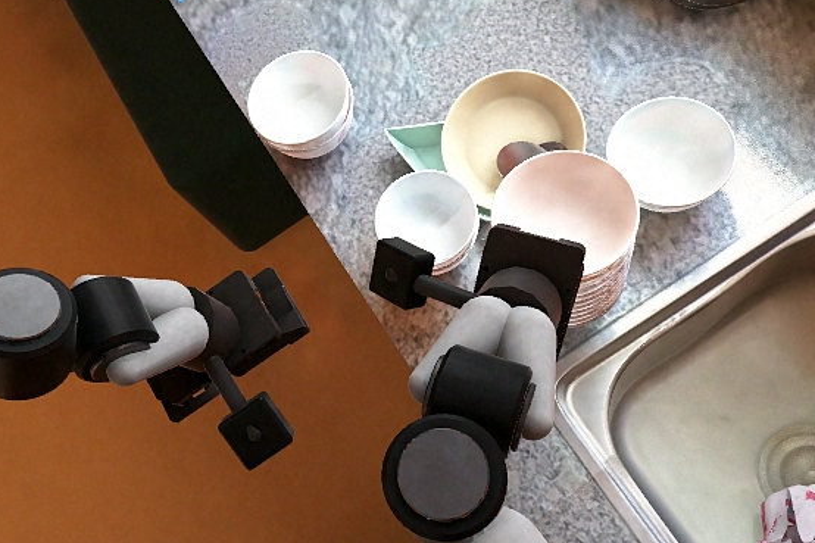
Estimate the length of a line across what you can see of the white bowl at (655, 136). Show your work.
Real size ~ 11.6 cm
Opposite edges: (640, 103), (707, 198)
Size in pixels = sqrt((707 - 640)**2 + (198 - 103)**2) = 116 px
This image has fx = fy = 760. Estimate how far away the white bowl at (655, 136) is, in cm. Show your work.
Distance from the camera = focal length * real size / size in pixels = 760 * 11.6 / 116 = 76.0 cm
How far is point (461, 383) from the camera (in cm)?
42.5
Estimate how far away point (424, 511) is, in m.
0.373
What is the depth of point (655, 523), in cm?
72.3
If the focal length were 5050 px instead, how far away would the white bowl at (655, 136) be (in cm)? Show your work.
Distance from the camera = focal length * real size / size in pixels = 5050 * 11.6 / 116 = 505.0 cm
